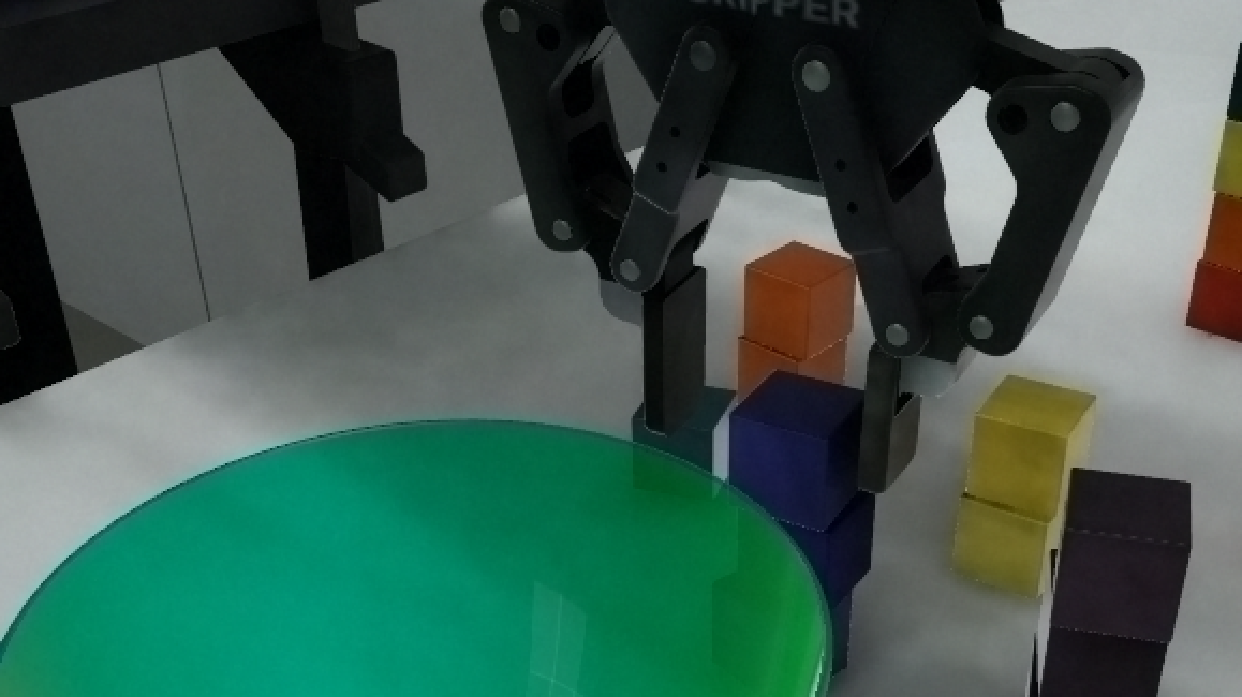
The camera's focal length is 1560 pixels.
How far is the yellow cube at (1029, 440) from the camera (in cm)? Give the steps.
Actual span: about 3.5 cm
Endpoints: (1014, 506), (1044, 382)
Span in pixels = sqrt((1044 - 1014)^2 + (506 - 382)^2) = 128 px
Depth = focal length * actual span / span in pixels = 1560 * 3.5 / 128 = 42.7 cm
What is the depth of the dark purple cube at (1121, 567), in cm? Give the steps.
Actual span: about 3.4 cm
Endpoints: (1111, 634), (1135, 476)
Span in pixels = sqrt((1135 - 1111)^2 + (634 - 476)^2) = 160 px
Depth = focal length * actual span / span in pixels = 1560 * 3.4 / 160 = 33.1 cm
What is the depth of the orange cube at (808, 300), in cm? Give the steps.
Actual span: about 3.4 cm
Endpoints: (744, 300), (853, 300)
Span in pixels = 853 - 744 = 109 px
Depth = focal length * actual span / span in pixels = 1560 * 3.4 / 109 = 48.7 cm
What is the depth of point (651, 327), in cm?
36.4
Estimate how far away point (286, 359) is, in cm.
55.0
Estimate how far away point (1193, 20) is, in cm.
88.1
